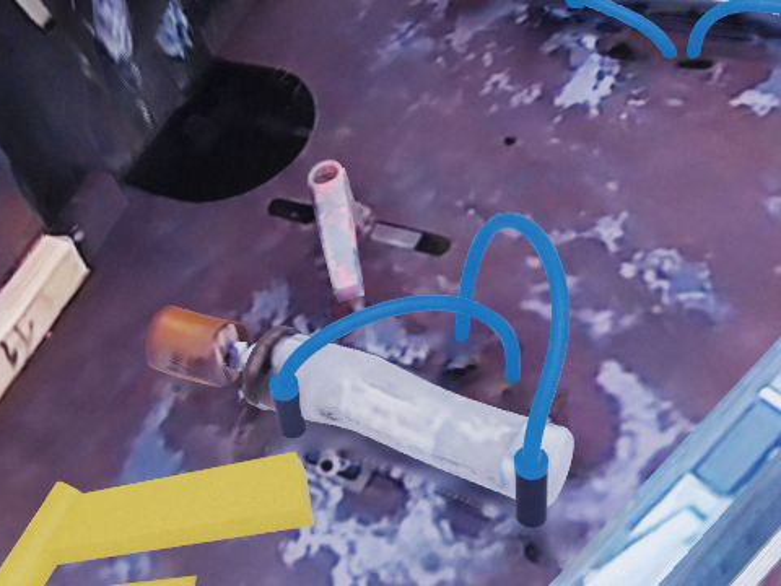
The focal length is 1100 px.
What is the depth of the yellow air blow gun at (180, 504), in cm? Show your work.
True size ≈ 12.2 cm
Opposite edges: (17, 541), (305, 476)
Size in the image = √((305 - 17)² + (541 - 476)²) = 295 px
Distance from the camera = focal length · true size / size in the image = 1100 · 12.2 / 295 = 45.5 cm
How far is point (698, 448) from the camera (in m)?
0.36
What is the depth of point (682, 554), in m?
0.35
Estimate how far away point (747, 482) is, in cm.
35.4
